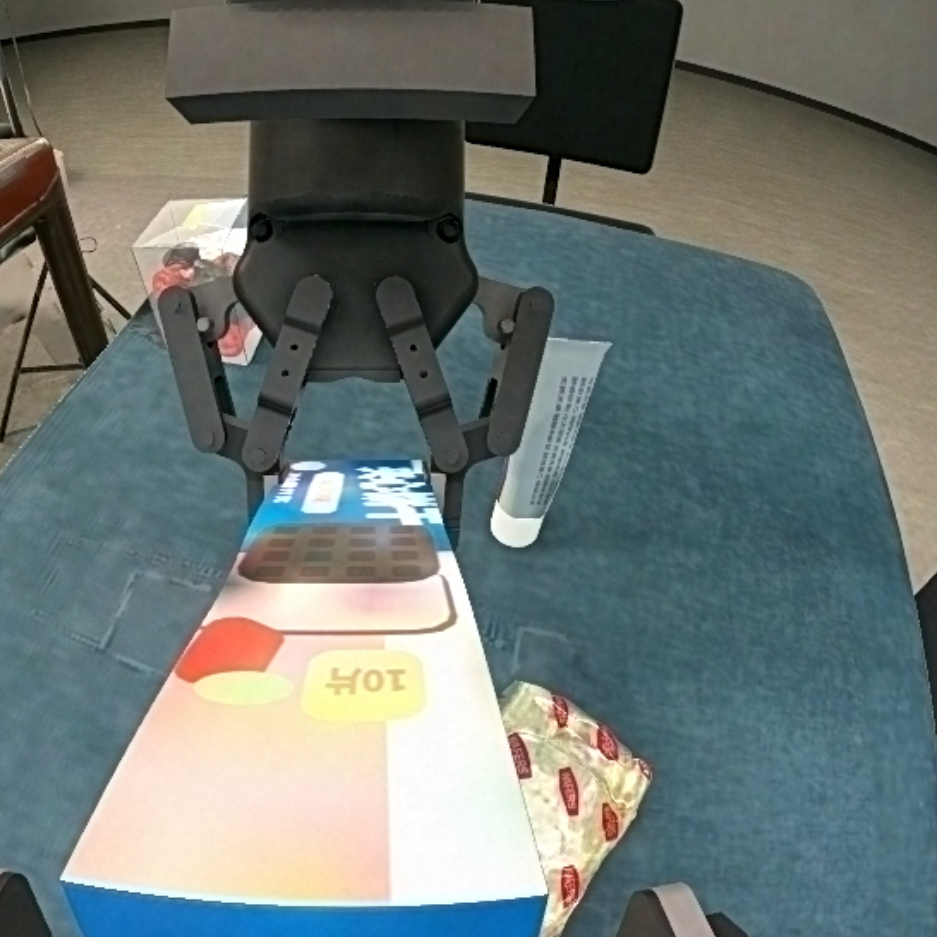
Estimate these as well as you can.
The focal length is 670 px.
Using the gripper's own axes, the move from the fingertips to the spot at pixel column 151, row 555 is 13.8 cm left, 7.0 cm down and 33.0 cm forward.
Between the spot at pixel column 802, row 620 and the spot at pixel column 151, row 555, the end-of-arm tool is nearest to the spot at pixel column 151, row 555.
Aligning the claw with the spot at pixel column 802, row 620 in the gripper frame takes 29.9 cm right and 10.8 cm down.
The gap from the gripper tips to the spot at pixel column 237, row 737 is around 3.0 cm.
